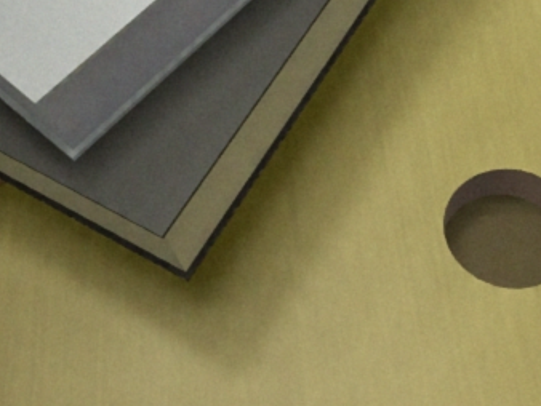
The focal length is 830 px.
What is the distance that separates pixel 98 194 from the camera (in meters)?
0.29

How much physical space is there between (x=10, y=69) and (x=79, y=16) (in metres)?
0.03

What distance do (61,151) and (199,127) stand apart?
0.05m

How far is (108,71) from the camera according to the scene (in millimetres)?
281

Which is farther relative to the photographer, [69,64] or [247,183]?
[247,183]

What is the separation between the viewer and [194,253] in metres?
0.31

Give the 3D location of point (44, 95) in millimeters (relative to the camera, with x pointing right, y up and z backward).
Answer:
(-71, 34, -261)

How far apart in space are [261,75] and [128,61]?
48 millimetres

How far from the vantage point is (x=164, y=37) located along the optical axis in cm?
29.3

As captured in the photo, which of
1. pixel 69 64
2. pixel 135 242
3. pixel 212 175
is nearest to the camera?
pixel 69 64

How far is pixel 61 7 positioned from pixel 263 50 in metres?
0.07

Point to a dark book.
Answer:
(162, 205)

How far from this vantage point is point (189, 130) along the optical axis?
29.3cm

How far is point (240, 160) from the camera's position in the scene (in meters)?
0.31

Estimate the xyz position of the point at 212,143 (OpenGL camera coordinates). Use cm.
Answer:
(-2.0, 2.1, -29.0)

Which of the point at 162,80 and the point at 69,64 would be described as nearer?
the point at 69,64

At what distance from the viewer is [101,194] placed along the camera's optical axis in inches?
11.27

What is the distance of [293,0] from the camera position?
31.4cm
